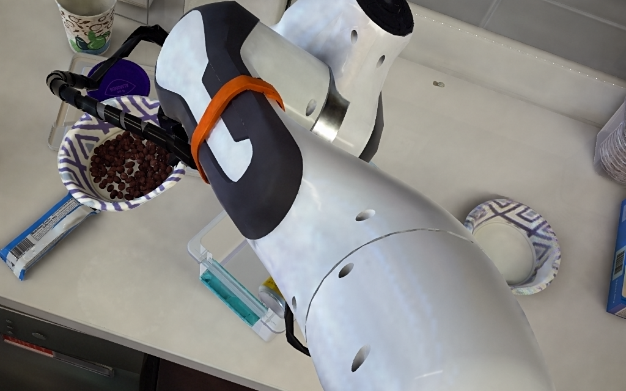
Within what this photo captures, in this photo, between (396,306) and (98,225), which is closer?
(396,306)

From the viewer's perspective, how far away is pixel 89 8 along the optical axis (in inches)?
47.90

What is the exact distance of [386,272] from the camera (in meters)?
0.39

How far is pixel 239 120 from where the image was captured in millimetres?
492

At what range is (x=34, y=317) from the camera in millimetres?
1081

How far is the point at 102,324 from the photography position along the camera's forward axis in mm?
1048

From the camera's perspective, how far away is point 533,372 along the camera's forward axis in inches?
13.71

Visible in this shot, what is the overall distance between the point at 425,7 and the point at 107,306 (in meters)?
0.65

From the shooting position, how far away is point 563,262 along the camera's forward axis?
48.37 inches

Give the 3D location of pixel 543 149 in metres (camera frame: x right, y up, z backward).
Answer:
(0.371, 0.074, -1.317)

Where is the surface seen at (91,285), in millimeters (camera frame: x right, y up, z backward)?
(-290, -117, -1069)

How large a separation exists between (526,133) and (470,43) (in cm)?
17.8

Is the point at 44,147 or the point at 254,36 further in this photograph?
the point at 44,147

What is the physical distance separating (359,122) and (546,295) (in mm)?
678

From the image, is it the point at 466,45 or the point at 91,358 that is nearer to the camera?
the point at 91,358

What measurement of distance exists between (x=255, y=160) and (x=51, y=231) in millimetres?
687

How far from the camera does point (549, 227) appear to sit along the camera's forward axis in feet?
3.96
